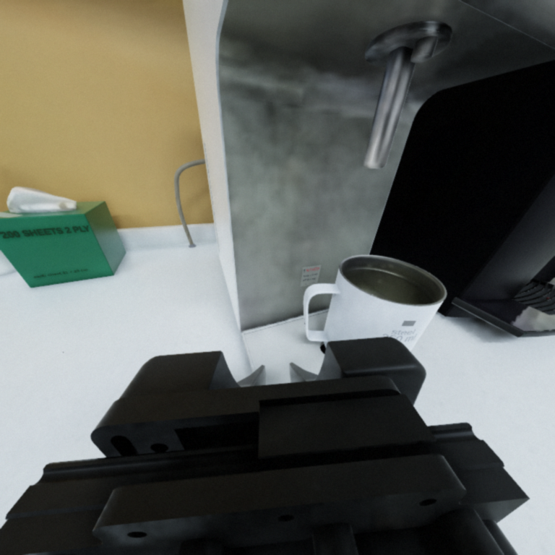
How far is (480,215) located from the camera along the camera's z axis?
0.240 m

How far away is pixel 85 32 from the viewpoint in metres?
0.296

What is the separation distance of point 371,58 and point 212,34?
88 mm

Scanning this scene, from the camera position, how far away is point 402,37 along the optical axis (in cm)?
8.3

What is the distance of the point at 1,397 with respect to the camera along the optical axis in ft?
0.575

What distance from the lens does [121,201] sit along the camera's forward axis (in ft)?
1.372

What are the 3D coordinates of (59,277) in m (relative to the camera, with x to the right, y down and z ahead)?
(-0.382, -0.001, 0.324)

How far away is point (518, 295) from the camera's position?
11.68 inches

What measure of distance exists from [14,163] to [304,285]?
0.566m

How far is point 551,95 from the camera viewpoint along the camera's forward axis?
0.181 metres

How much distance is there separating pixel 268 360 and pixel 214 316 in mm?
121

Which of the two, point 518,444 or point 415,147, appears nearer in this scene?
point 518,444

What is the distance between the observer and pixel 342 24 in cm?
8.4

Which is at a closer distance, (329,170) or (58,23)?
(329,170)

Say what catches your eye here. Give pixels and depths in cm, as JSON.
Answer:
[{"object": "white mug", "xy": [381, 303], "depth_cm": 13.5}, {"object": "green tissue box", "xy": [36, 238], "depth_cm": 28.9}]

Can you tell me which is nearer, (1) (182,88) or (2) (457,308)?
(2) (457,308)

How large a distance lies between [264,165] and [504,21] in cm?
12.8

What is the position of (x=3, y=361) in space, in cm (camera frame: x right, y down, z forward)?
(-30.4, 9.3, 20.5)
